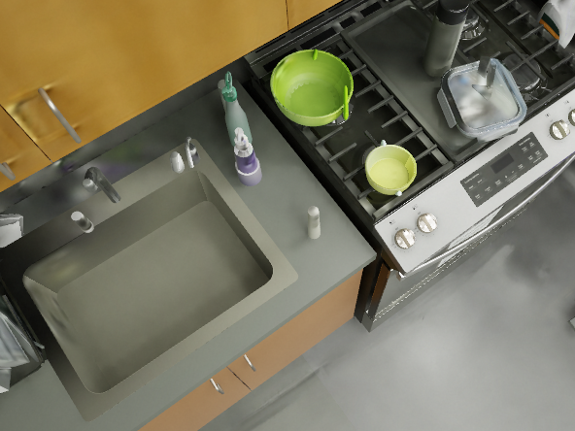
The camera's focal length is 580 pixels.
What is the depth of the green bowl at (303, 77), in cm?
139.1
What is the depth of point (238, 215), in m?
1.446
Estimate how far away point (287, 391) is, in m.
2.139
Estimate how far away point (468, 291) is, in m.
2.314
